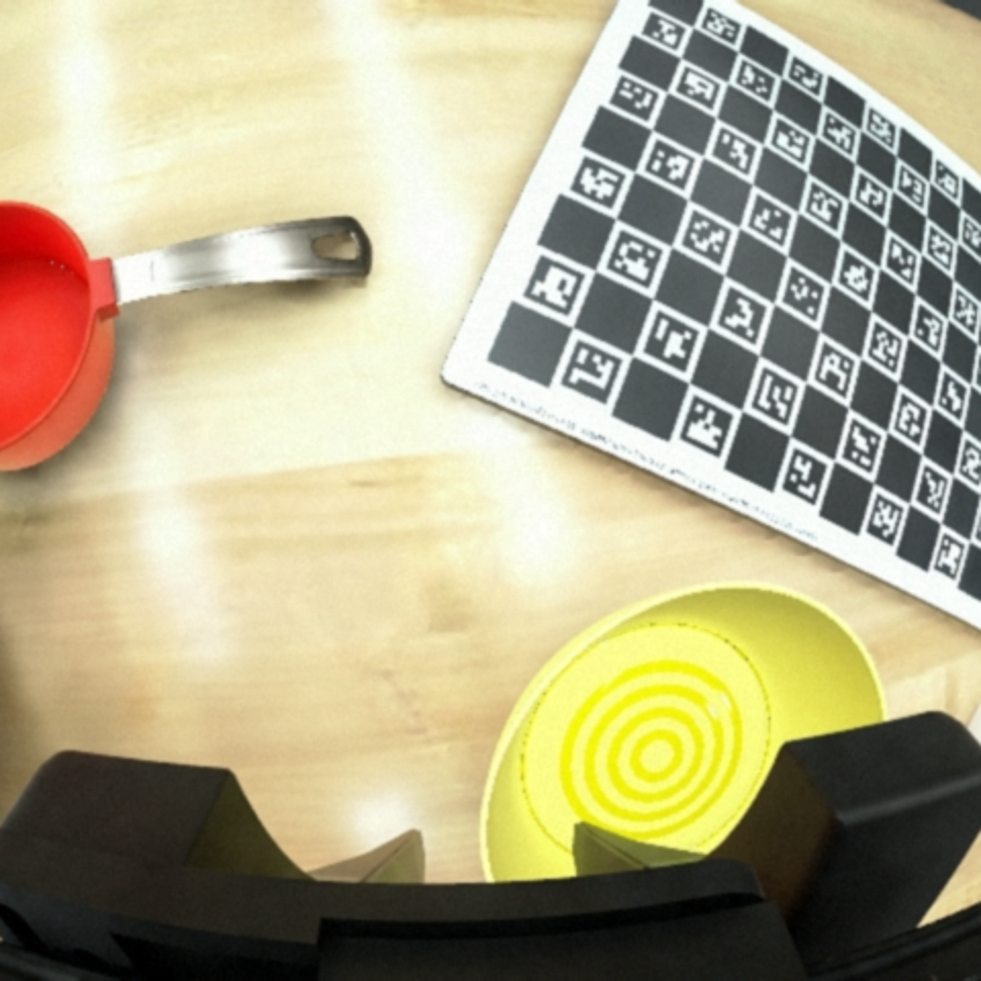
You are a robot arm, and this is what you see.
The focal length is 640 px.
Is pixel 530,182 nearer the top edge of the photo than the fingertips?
Yes
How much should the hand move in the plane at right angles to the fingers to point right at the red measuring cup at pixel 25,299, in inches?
Left 5.7 inches / up 5.2 inches
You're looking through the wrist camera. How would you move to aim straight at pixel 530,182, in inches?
Right 0.6 inches / up 6.2 inches
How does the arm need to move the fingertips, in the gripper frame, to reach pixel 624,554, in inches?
Right 1.6 inches / up 1.8 inches / forward 2.6 inches
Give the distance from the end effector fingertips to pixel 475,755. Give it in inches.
1.6 inches
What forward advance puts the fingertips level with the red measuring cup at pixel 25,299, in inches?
2.7 inches
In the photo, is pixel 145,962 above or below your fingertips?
Below
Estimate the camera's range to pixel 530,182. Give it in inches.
7.2 inches
